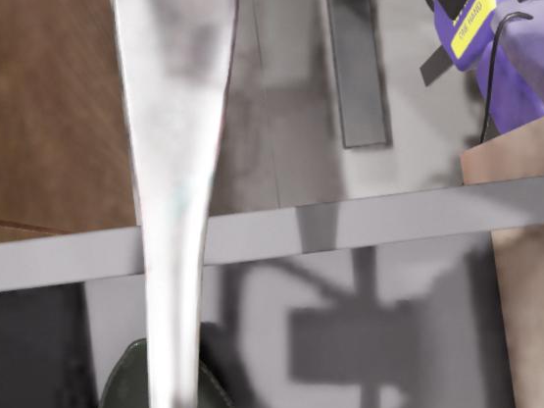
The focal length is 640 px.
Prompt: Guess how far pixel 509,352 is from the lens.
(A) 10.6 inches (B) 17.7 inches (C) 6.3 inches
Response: (A)

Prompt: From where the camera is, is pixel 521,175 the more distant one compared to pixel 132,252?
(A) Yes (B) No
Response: (A)

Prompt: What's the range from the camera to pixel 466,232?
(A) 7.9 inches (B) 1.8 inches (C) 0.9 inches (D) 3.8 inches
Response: (A)

